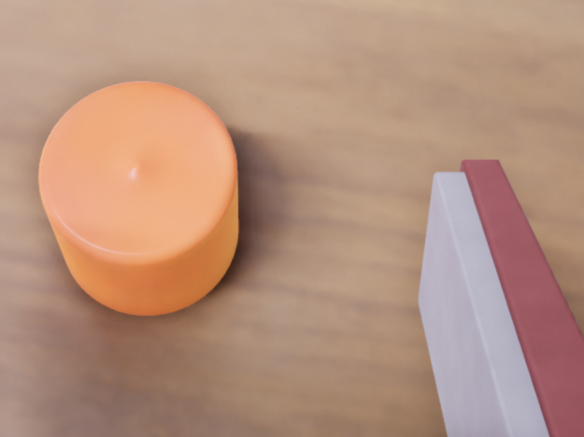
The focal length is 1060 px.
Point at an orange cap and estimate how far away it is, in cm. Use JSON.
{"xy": [140, 200], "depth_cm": 13.9}
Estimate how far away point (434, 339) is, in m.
0.107
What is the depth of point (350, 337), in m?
0.155
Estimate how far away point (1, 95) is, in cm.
17.3
